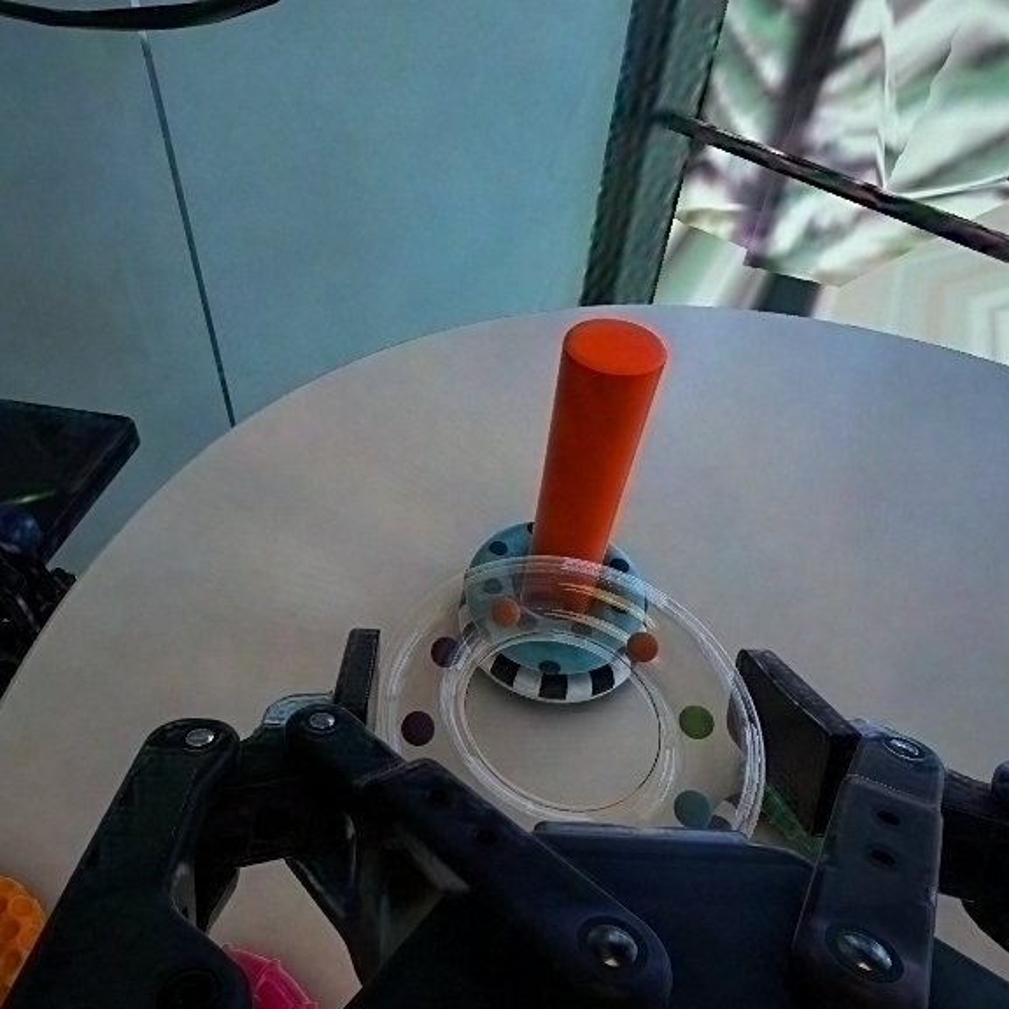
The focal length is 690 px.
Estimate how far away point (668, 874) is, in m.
0.088
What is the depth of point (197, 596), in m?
0.423
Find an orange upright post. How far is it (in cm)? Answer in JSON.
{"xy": [578, 470], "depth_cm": 29.7}
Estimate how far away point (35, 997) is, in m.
0.065
